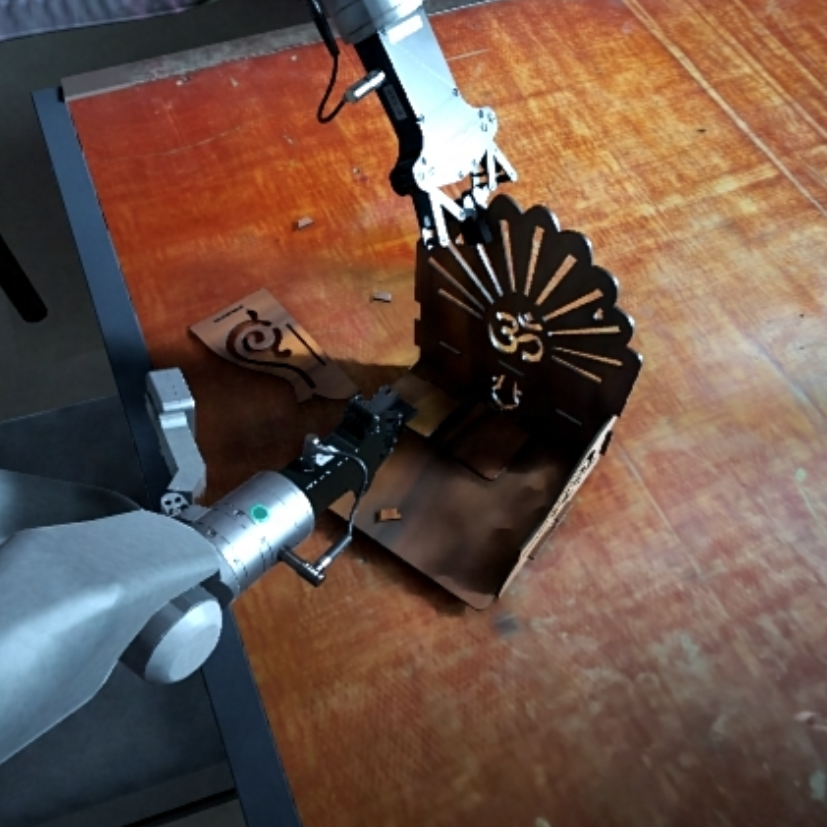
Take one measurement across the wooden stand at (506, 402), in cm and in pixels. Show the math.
Real size ≈ 29.3 cm
Edges: (461, 600), (551, 210)
Size in the image = √((551 - 461)² + (600 - 210)²) = 400 px
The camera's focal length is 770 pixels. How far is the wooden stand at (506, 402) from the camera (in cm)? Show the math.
Depth = focal length × real size / size in the image = 770 × 29.3 / 400 = 56.4 cm
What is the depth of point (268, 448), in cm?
66.8
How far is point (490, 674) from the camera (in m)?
0.584
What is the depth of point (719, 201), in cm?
83.5
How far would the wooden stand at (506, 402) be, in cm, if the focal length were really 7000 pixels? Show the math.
Depth = focal length × real size / size in the image = 7000 × 29.3 / 400 = 512.8 cm
